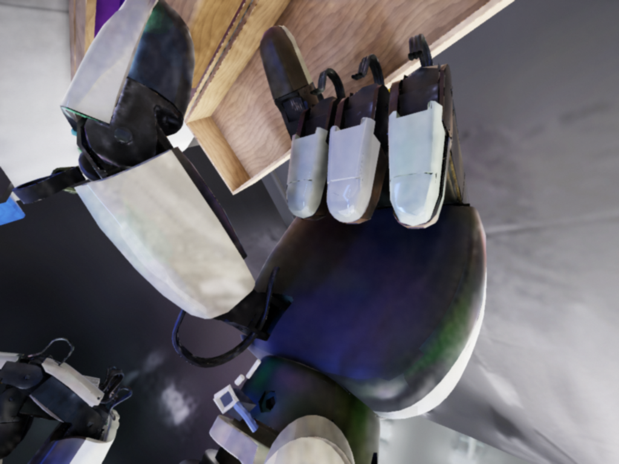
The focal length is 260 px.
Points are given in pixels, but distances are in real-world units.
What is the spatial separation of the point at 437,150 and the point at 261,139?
21.2 cm

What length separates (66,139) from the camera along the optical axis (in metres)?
0.220

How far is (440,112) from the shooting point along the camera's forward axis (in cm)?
7.1

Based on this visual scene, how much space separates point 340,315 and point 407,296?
0.022 meters

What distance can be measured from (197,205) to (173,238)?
0.011 metres

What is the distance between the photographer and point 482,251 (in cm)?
9.2

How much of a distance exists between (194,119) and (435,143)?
25.9 centimetres

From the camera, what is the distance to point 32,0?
11.5 centimetres

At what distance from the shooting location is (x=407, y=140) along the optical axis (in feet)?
0.235

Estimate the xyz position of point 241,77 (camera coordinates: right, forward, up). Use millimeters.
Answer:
(-59, 228, 133)

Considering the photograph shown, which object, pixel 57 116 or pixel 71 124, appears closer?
pixel 71 124

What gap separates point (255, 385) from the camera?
8.4 centimetres

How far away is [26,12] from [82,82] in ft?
0.359

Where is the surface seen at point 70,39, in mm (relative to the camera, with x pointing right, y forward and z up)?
(-125, 138, 101)

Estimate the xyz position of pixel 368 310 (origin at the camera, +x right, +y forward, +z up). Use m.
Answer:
(0.018, 0.083, -0.025)

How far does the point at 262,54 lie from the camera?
0.391ft

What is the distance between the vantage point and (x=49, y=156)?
0.758ft

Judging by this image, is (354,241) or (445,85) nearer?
(445,85)

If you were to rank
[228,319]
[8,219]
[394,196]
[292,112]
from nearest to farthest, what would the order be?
[394,196]
[228,319]
[292,112]
[8,219]

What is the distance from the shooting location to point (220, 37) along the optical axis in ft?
0.433

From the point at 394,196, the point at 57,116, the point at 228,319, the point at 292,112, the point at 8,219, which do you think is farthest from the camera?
the point at 8,219

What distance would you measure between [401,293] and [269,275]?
0.198 ft
